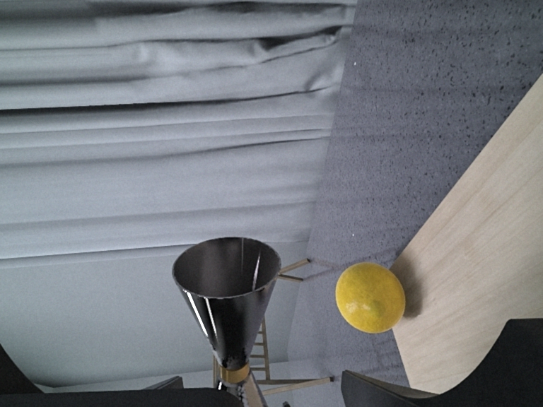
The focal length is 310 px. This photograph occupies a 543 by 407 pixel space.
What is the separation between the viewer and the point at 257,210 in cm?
78.8

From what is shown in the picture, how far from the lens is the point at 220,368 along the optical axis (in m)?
0.128

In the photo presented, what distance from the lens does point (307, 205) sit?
0.792m

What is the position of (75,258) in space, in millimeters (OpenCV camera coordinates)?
(-549, 155, 874)

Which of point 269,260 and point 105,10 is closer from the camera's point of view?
point 269,260

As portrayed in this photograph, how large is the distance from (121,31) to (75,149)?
0.256m

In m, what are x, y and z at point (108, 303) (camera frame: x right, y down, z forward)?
(-0.742, 0.456, 1.422)

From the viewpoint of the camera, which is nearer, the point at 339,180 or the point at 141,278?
the point at 339,180

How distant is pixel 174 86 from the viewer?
49.7cm

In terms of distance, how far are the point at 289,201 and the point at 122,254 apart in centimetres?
50.2

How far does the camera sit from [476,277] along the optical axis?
0.207 meters

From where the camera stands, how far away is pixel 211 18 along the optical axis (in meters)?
0.431

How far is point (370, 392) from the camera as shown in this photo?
0.362ft

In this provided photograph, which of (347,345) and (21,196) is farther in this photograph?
(21,196)

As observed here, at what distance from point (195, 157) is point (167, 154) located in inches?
2.10

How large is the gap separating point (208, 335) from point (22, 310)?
5.658ft

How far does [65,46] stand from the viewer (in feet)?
1.433
